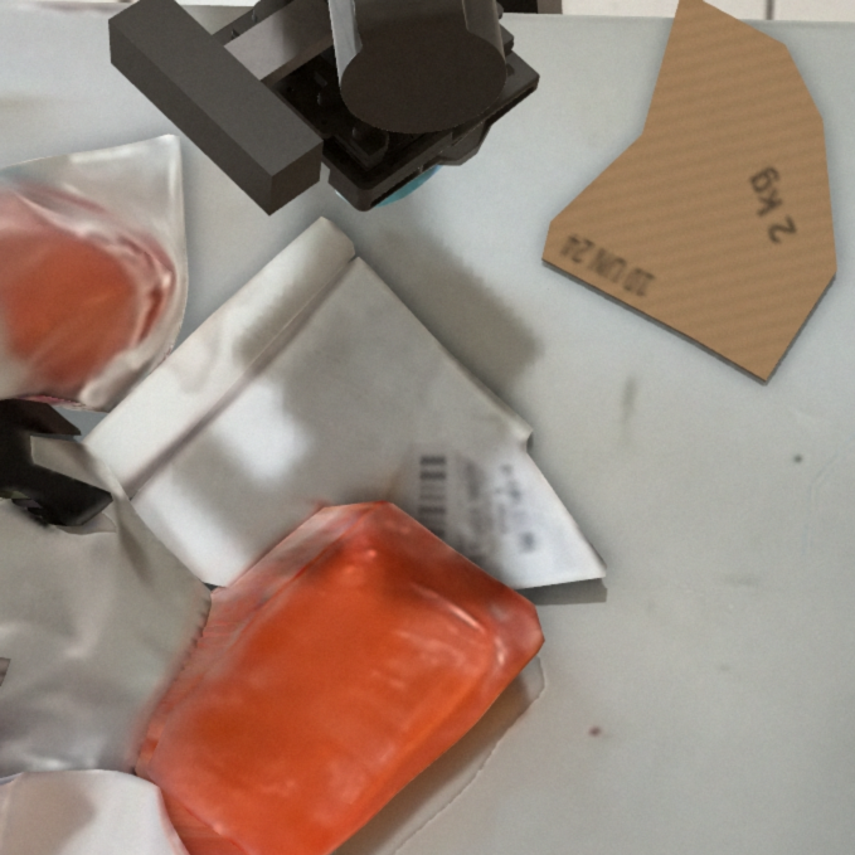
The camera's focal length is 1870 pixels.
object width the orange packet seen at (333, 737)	7.0 inches
